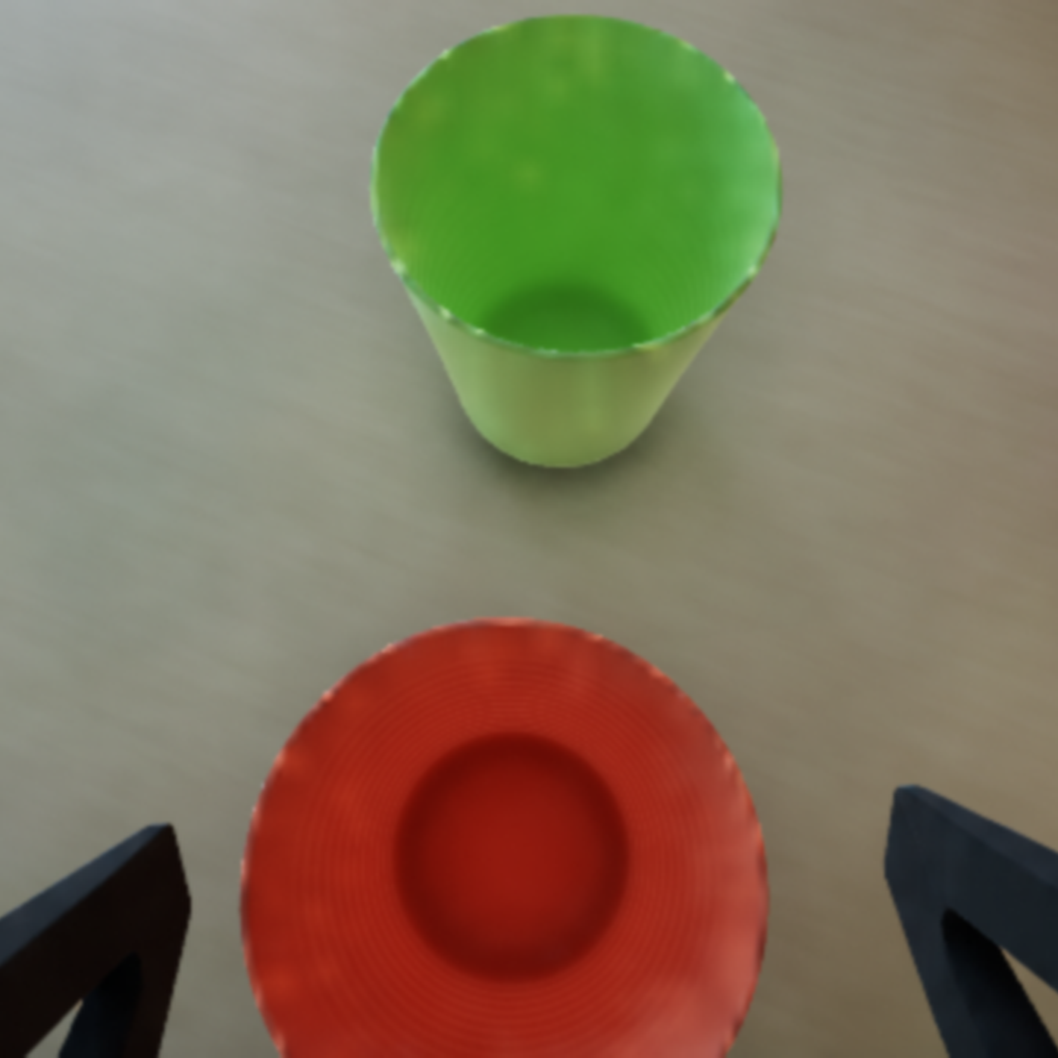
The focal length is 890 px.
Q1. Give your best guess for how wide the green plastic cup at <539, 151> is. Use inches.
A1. 3.0

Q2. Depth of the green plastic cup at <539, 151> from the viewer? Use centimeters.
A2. 20.7

